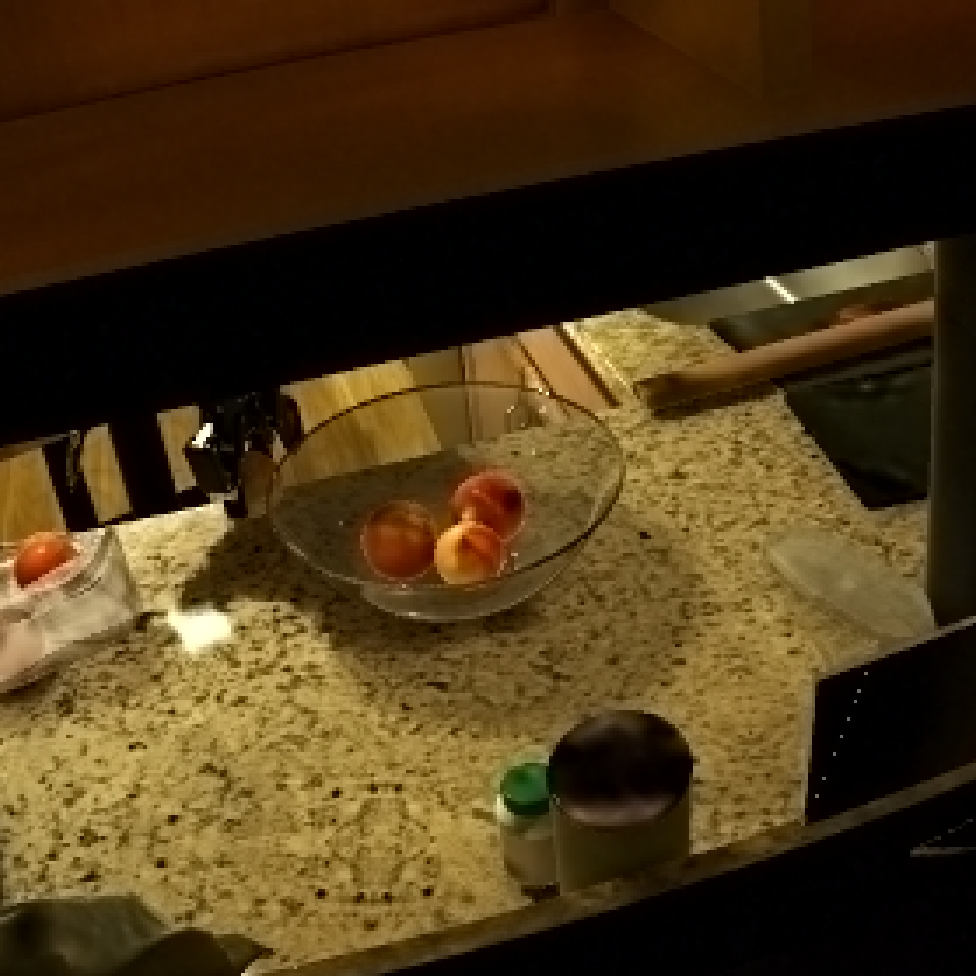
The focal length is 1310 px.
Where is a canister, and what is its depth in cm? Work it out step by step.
Location: (641, 802)
Edge pixels: (549, 807), (692, 790)
Apparent size = √((692 - 549)² + (807 - 790)²) = 144 px
True size ≈ 8.1 cm
Distance = focal length × true size / apparent size = 1310 × 8.1 / 144 = 73.7 cm
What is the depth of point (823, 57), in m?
0.64
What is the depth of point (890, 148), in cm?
50.4
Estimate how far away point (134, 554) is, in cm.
119.0
